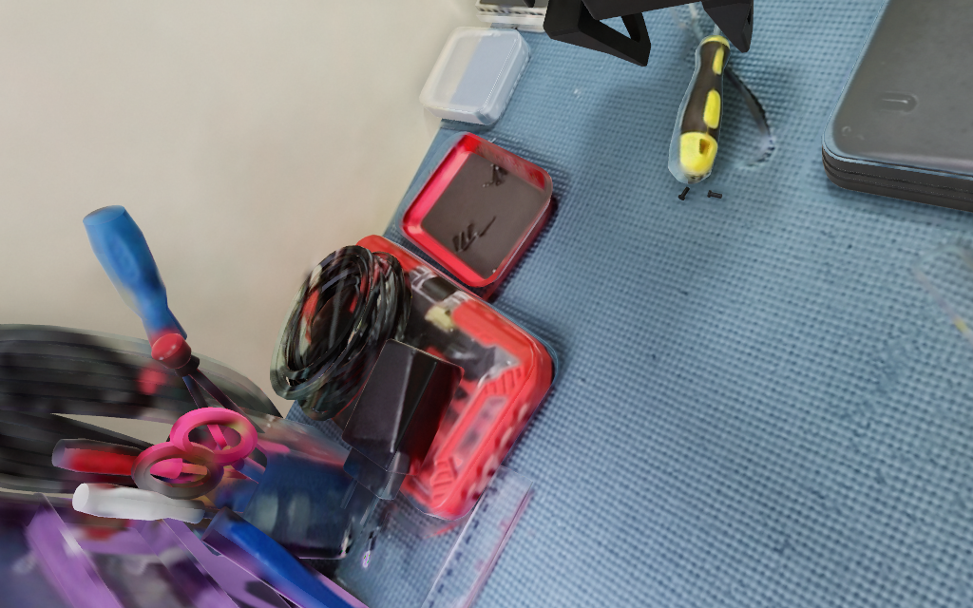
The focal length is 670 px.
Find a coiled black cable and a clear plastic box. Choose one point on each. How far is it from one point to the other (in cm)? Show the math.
Coiled black cable: pixel (333, 315), depth ≈ 42.3 cm
Clear plastic box: pixel (478, 89), depth ≈ 46.0 cm
Offset in the image plane ≈ 17.9 cm
Depth offset = 46.0 - 42.3 = 3.7 cm
Total distance = √(offset in the image plane² + depth offset²) = √(17.9² + 3.7²) = 18.3 cm
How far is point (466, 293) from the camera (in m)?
0.404
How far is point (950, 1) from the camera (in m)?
0.298
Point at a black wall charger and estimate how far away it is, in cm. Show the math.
Position in the image: (396, 385)
Edge pixels: (349, 417), (427, 453)
Apparent span = √((427 - 349)² + (453 - 417)²) = 86 px
True span ≈ 4.8 cm
Distance = focal length · true span / apparent span = 670 · 4.8 / 86 = 37.4 cm
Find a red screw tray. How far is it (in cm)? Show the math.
Position in the image: (481, 199)
Edge pixels: (436, 261), (510, 152)
Apparent span = √((510 - 436)² + (261 - 152)²) = 132 px
True span ≈ 8.5 cm
Distance = focal length · true span / apparent span = 670 · 8.5 / 132 = 43.1 cm
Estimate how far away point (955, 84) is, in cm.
28.5
